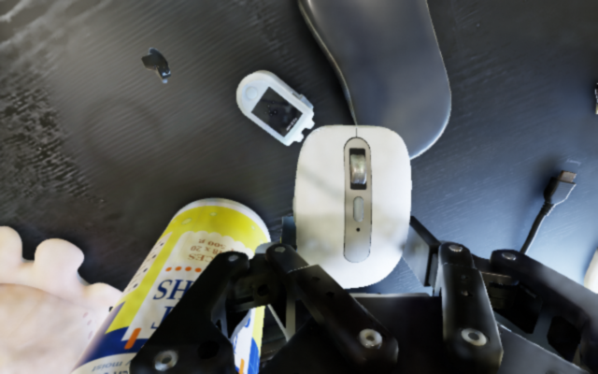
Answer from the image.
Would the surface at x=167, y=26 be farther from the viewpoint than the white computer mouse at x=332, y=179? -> yes
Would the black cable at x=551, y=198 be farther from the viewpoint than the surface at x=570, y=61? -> yes
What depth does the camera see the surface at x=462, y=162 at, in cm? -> around 28.2 centimeters
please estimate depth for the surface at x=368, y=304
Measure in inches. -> around 3.6 inches
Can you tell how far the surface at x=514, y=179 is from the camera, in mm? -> around 292 millimeters
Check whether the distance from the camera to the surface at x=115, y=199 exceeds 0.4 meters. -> no
